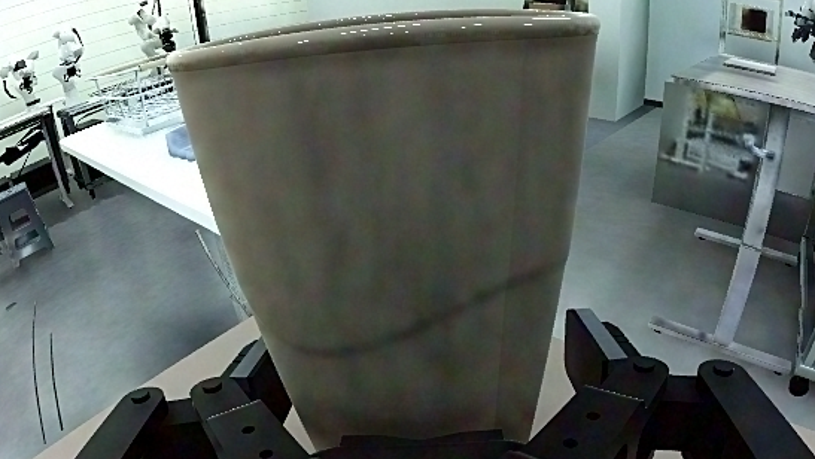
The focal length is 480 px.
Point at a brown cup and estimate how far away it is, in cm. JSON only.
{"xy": [428, 160], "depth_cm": 6.5}
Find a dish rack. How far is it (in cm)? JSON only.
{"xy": [152, 121], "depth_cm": 92.5}
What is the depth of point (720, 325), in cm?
145.6
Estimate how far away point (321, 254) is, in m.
0.072
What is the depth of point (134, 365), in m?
1.559
